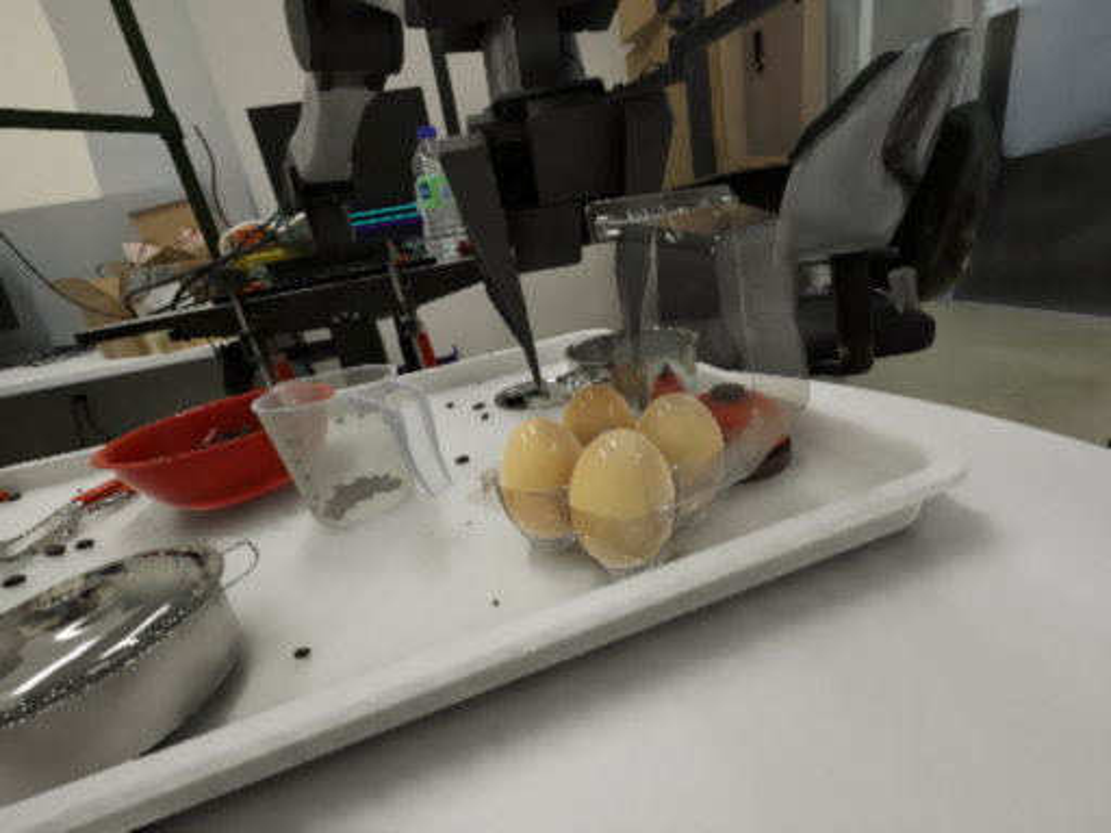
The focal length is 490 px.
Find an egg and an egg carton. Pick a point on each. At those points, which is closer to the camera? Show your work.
Egg: at (541, 452), depth ~ 22.1 cm
Egg carton: at (695, 289), depth ~ 14.0 cm
Comparison: 14.0 < 22.1
Closer: egg carton
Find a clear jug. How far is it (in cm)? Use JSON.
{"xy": [352, 437], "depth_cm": 27.5}
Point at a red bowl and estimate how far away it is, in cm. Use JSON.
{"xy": [215, 471], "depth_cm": 32.4}
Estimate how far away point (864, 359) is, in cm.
117.5
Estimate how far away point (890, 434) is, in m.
0.244
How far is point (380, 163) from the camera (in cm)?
117.9
